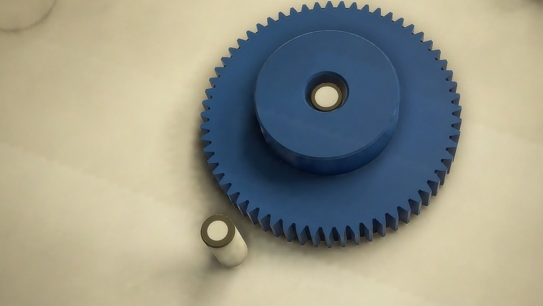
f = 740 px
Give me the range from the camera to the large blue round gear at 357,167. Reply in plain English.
The distance from the camera to the large blue round gear at 357,167 is 170 millimeters.
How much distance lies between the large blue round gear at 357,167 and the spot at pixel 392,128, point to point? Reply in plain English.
As the crow flies, the large blue round gear at 357,167 to the spot at pixel 392,128 is 12 millimeters.
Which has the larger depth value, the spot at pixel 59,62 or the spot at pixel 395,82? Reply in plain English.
Of the two, the spot at pixel 59,62 and the spot at pixel 395,82, the farther is the spot at pixel 59,62.
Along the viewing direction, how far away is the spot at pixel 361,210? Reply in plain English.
The distance from the camera to the spot at pixel 361,210 comes out to 167 millimeters.
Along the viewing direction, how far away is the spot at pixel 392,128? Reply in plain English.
From where the picture was taken, the spot at pixel 392,128 is about 169 millimeters away.
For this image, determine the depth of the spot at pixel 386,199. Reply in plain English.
The distance between the lens and the spot at pixel 386,199 is 167 millimeters.
